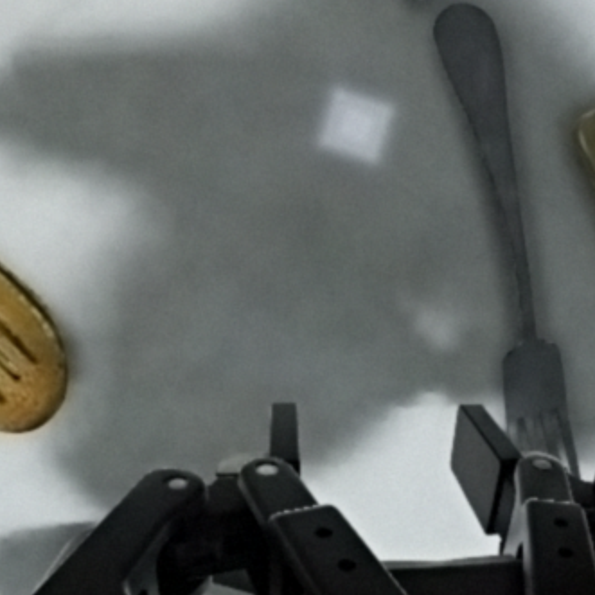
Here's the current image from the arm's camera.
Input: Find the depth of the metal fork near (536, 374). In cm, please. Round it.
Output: 21 cm
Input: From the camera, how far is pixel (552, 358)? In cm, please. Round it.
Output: 21 cm
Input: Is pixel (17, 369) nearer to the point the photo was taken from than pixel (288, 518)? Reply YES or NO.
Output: NO
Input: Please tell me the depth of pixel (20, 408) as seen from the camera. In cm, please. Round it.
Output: 21 cm
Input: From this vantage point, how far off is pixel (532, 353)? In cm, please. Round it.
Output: 21 cm
